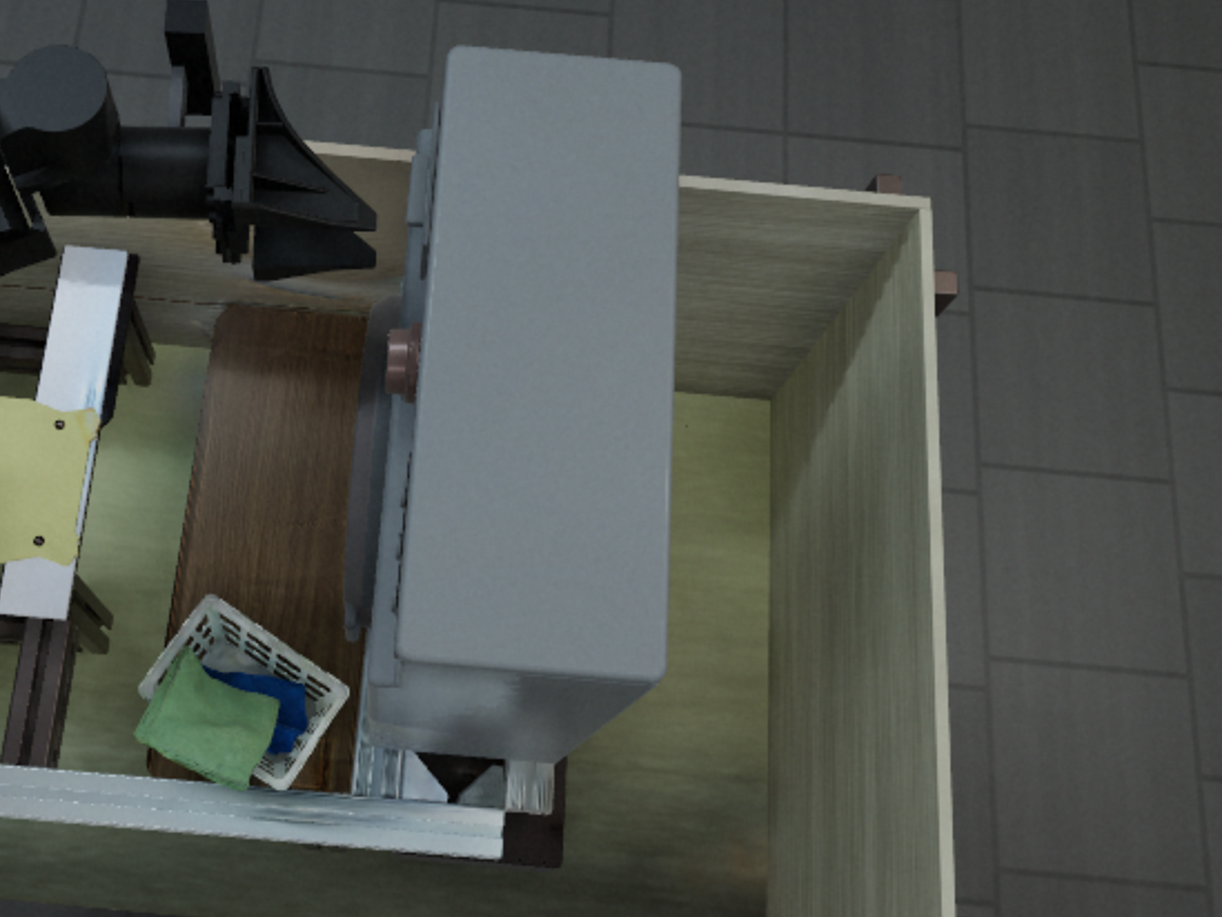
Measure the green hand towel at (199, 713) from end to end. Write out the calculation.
True span: about 9.9 cm
Edges: (157, 690), (264, 749)
Span in the image = sqrt((264 - 157)^2 + (749 - 690)^2) = 122 px
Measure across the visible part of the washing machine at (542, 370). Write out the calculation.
True span: about 48.7 cm
Edges: (509, 758), (570, 55)
Span in the image = sqrt((570 - 509)^2 + (758 - 55)^2) = 706 px
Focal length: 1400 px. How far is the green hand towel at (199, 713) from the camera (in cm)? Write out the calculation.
Distance from the camera = focal length * true span / span in the image = 1400 * 9.9 / 122 = 113.6 cm
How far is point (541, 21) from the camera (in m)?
2.44
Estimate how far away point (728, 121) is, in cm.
238.6
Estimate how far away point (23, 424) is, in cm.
116.4
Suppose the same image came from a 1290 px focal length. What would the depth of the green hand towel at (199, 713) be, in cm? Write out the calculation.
Distance from the camera = focal length * true span / span in the image = 1290 * 9.9 / 122 = 104.7 cm
